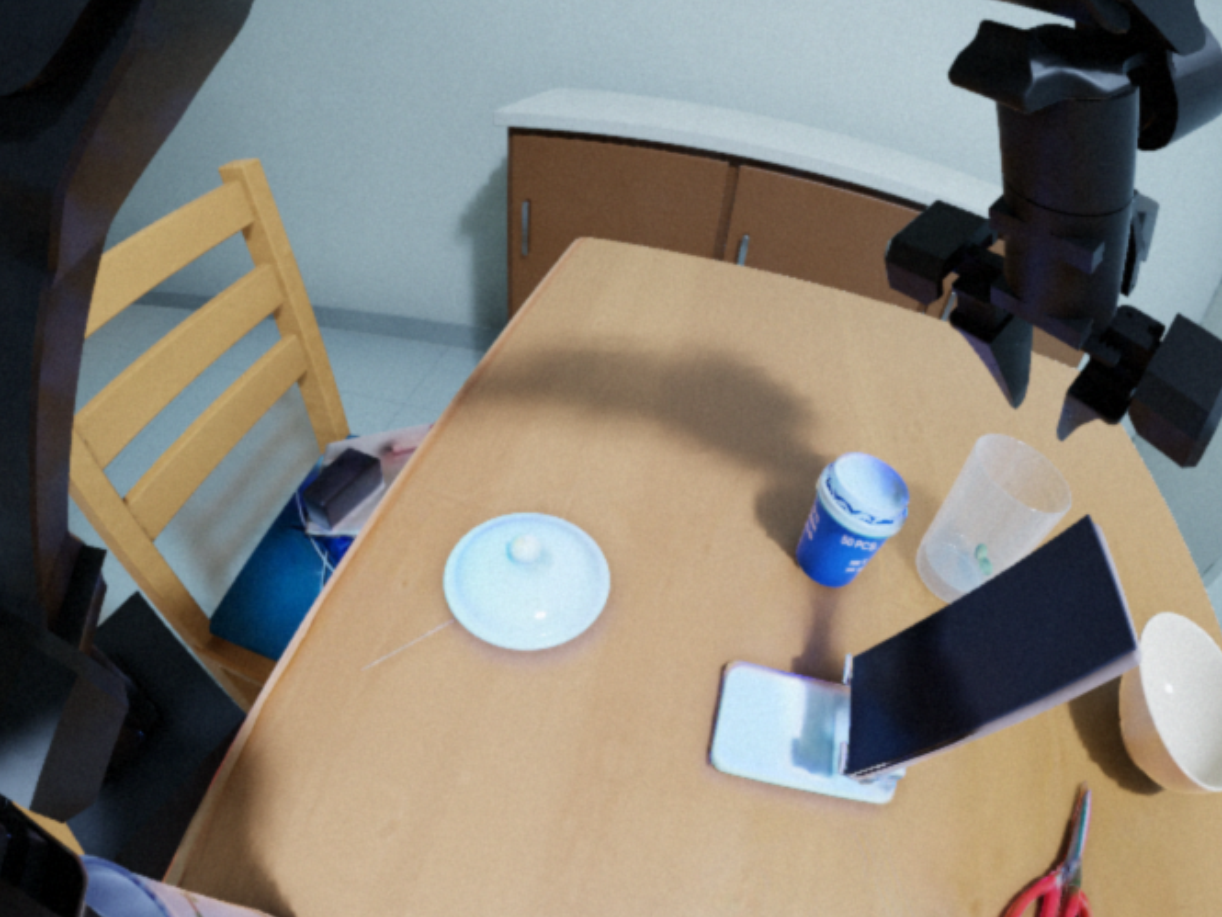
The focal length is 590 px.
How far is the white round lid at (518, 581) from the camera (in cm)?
35.5
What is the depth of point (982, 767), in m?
0.269
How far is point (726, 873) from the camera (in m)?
0.236
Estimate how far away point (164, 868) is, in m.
0.234
